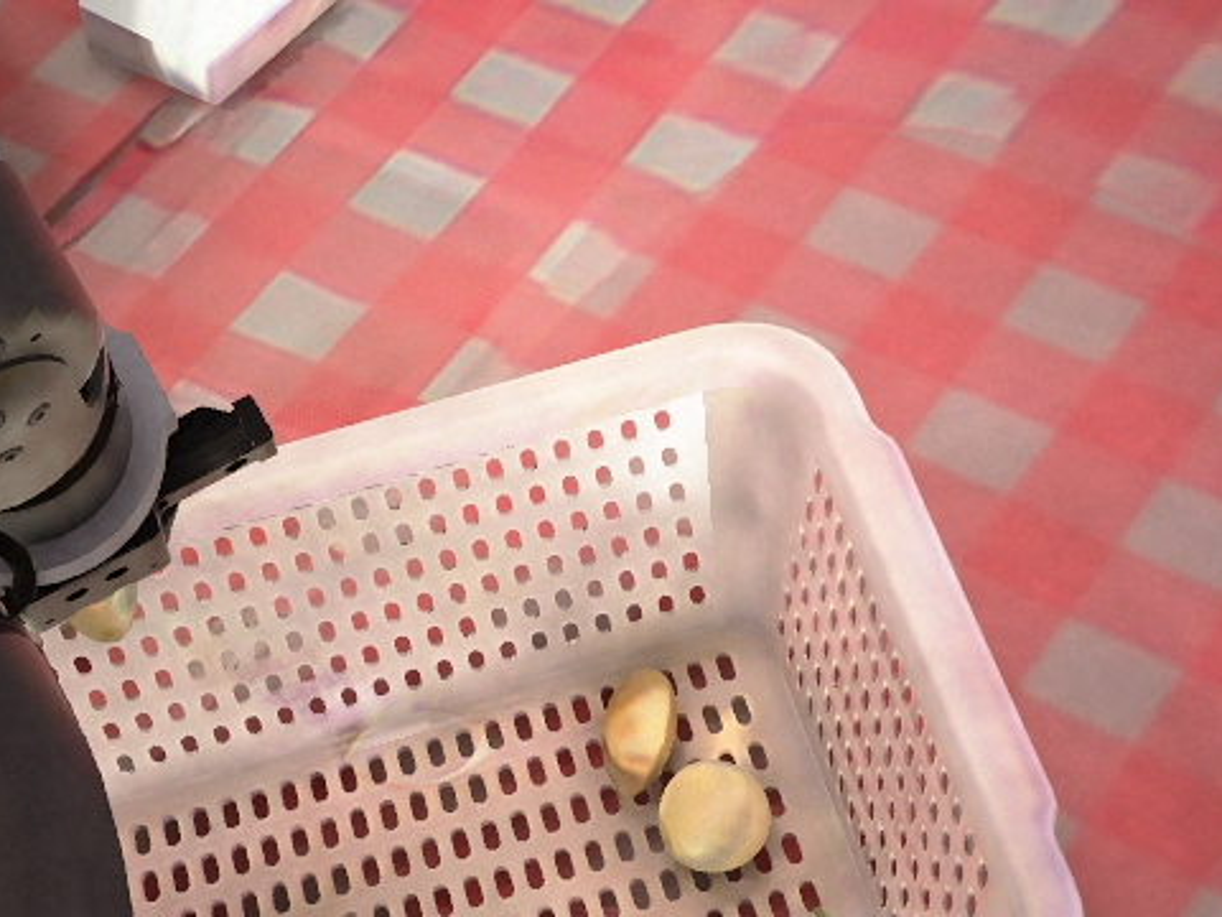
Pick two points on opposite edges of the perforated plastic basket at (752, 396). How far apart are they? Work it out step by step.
Real size ≈ 23.3 cm
Edge pixels: (142, 618), (975, 618)
Size in the image = 975 - 142 = 833 px
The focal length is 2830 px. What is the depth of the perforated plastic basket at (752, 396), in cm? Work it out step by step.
Depth = focal length × real size / size in the image = 2830 × 23.3 / 833 = 79.2 cm
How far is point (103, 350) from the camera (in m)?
0.577
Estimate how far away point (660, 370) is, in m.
0.775
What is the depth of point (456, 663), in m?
0.815
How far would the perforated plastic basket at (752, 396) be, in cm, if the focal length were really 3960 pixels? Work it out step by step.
Depth = focal length × real size / size in the image = 3960 × 23.3 / 833 = 110.8 cm
